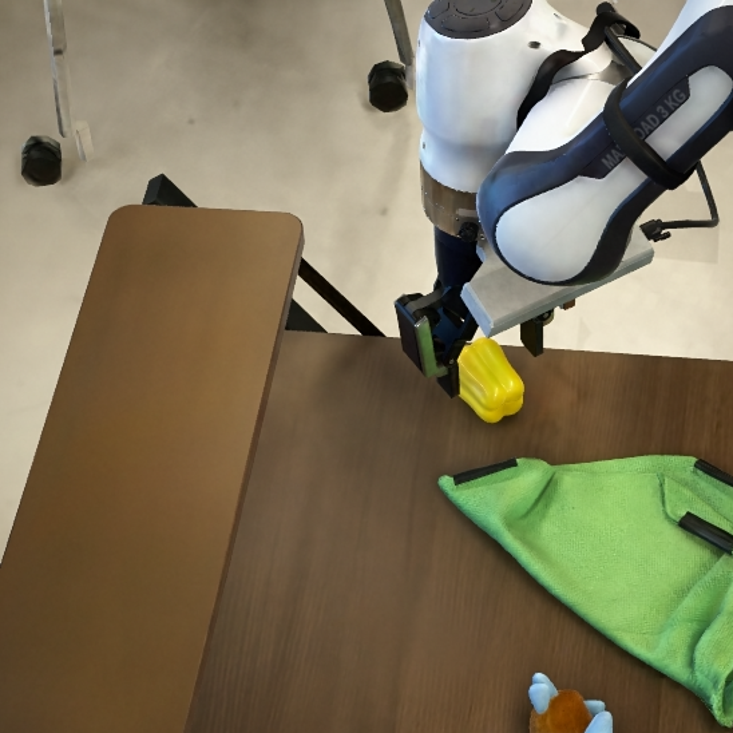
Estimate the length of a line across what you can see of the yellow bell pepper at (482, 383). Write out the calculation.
Physical size ≈ 4.6 cm
Endpoints: (461, 397), (511, 366)
Size in pixels = √((511 − 461)² + (397 − 366)²) = 59 px
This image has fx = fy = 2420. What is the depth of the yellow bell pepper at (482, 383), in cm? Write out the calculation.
Distance = focal length × physical size ÷ size in pixels = 2420 × 4.6 ÷ 59 = 188.7 cm
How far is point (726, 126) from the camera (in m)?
1.421
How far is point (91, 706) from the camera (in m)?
1.521
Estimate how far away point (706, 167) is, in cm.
304.5
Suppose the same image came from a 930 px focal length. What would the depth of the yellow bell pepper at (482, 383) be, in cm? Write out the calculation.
Distance = focal length × physical size ÷ size in pixels = 930 × 4.6 ÷ 59 = 72.5 cm
